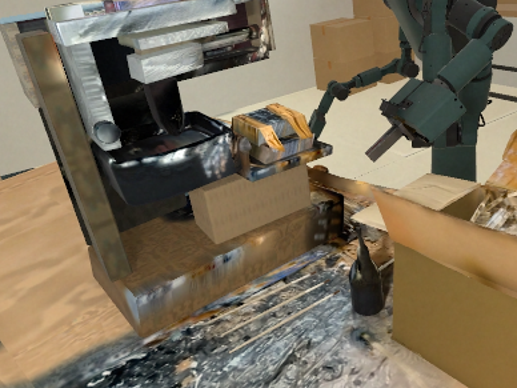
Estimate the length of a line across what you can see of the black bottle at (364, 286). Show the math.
True size ≈ 4.8 cm
Edges: (350, 288), (382, 284)
Apparent size = √((382 - 350)² + (288 - 284)²) = 32 px
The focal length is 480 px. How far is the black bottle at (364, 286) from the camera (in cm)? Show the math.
Depth = focal length · true size / apparent size = 480 · 4.8 / 32 = 72.0 cm
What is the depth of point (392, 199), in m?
0.551
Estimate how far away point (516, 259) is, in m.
0.460
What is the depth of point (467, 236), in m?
0.494
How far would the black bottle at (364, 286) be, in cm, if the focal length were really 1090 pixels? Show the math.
Depth = focal length · true size / apparent size = 1090 · 4.8 / 32 = 163.5 cm
